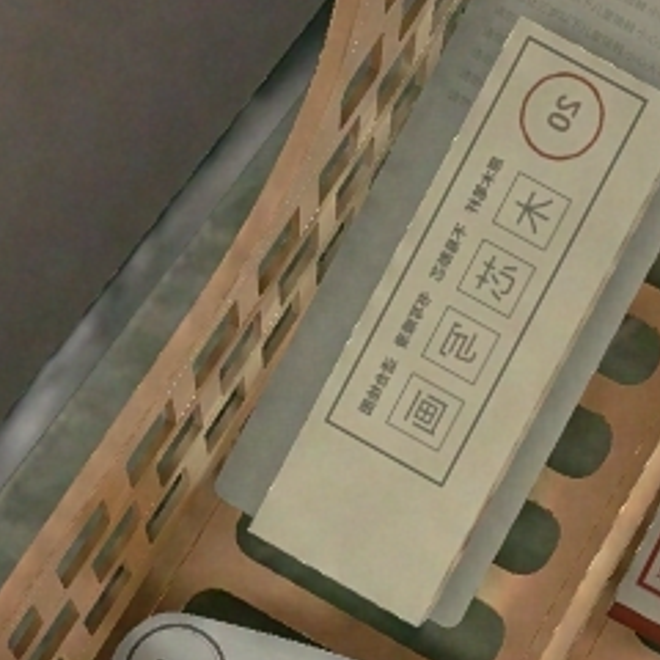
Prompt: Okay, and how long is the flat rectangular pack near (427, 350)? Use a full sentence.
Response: The longest measurement of the flat rectangular pack near (427, 350) is around 11.5 cm.

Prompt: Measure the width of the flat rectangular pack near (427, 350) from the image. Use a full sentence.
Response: Edge to edge, the flat rectangular pack near (427, 350) spans 4.0 cm.

